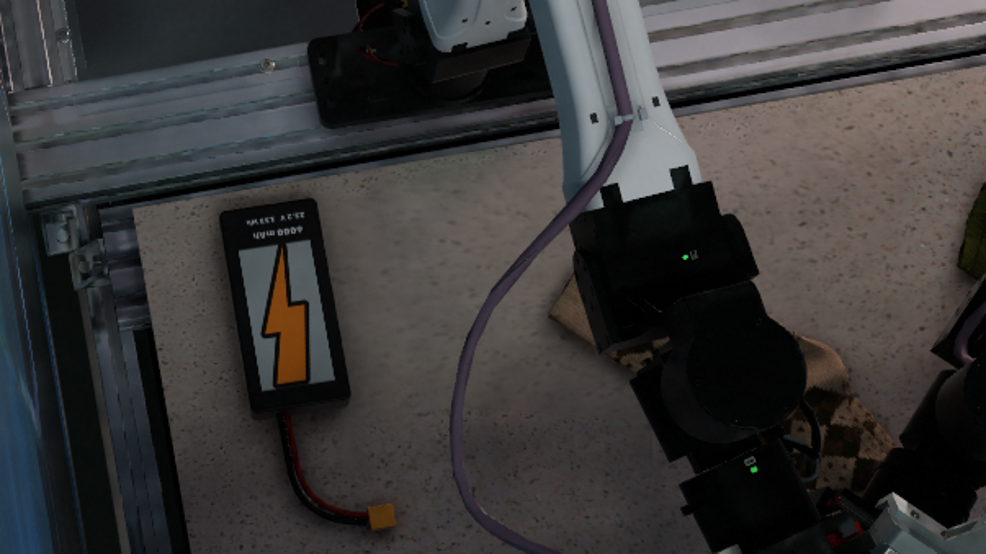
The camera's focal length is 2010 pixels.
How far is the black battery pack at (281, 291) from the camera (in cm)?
146.0
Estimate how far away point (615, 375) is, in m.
1.43
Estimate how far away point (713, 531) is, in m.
1.02
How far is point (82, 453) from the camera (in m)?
2.20
